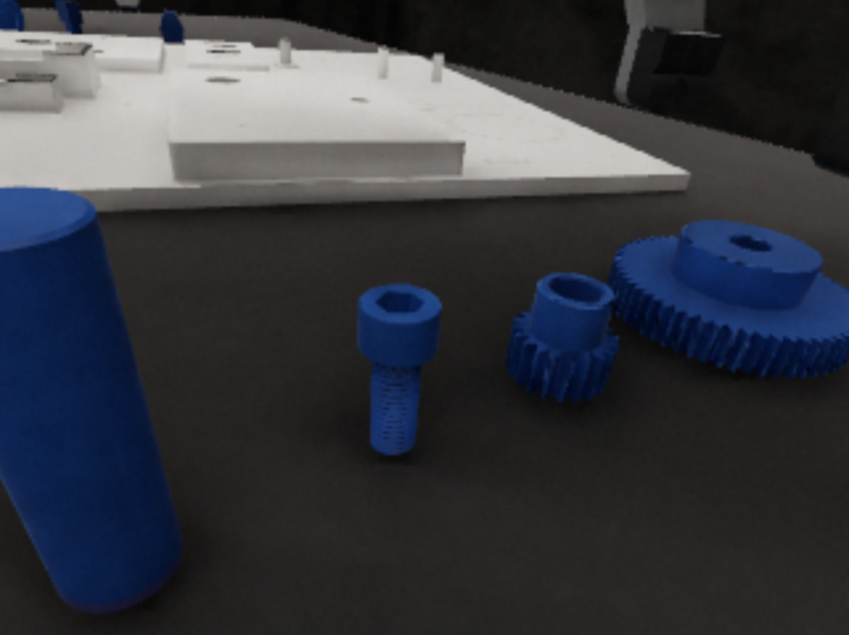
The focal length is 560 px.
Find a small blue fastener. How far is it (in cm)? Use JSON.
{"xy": [400, 321], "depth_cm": 8.1}
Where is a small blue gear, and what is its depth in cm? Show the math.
Position in the image: (585, 353)
Edges: (553, 396), (577, 275)
Size in pixels = sqrt((577 - 553)^2 + (396 - 275)^2) = 123 px
Real size: about 2.6 cm
Depth = focal length * real size / size in pixels = 560 * 2.6 / 123 = 11.8 cm
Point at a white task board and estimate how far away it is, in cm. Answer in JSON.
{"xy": [329, 104], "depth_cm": 24.7}
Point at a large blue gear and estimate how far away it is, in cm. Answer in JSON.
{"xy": [789, 308], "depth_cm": 13.7}
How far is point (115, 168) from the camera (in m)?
0.197
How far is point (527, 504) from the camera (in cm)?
9.5
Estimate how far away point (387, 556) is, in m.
0.084
